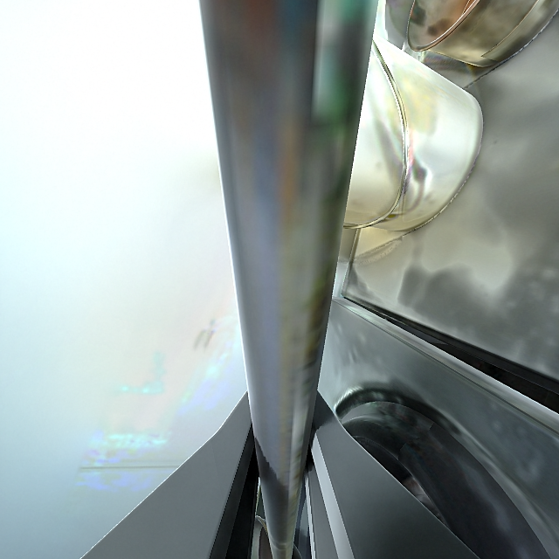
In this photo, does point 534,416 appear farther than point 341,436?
Yes

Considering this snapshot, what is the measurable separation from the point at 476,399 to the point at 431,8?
467mm

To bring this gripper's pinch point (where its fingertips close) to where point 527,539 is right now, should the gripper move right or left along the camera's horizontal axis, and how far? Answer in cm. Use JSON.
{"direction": "right", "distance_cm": 16.6}

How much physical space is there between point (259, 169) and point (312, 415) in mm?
56

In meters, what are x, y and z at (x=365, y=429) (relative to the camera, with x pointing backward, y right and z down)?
(-0.324, 0.093, 0.162)

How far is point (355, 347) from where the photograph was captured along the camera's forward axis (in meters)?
0.426

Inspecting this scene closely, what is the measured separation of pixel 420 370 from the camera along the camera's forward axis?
0.312m

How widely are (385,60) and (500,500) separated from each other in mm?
400

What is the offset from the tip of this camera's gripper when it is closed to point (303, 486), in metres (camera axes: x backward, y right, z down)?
(-0.266, 0.029, 0.217)

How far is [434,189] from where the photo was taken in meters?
0.372

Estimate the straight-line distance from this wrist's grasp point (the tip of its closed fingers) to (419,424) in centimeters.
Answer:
25.6

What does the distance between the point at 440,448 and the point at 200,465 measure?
0.941ft

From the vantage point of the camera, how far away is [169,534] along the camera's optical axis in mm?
43

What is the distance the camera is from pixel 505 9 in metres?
0.298

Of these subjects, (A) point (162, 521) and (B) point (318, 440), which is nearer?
(A) point (162, 521)

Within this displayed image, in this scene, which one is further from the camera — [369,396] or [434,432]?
[369,396]

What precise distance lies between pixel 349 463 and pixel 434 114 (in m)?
0.383

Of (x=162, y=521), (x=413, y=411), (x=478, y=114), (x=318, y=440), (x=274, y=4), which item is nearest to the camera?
(x=274, y=4)

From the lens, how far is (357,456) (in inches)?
2.40

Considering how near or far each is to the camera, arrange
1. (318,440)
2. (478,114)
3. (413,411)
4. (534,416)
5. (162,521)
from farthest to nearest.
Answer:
(478,114) → (413,411) → (534,416) → (318,440) → (162,521)

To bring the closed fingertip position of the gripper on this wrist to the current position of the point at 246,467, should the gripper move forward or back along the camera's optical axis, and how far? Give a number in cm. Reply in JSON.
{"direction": "back", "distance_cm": 3.8}

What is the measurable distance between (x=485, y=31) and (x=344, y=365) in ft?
1.399

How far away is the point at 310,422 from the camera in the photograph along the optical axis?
0.069 m

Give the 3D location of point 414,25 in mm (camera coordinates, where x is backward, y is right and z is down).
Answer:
(-382, 172, -324)

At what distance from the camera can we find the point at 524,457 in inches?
8.41

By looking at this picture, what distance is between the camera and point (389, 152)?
0.328 metres

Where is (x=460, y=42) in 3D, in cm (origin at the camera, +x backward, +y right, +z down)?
(-32.9, 19.9, -26.1)
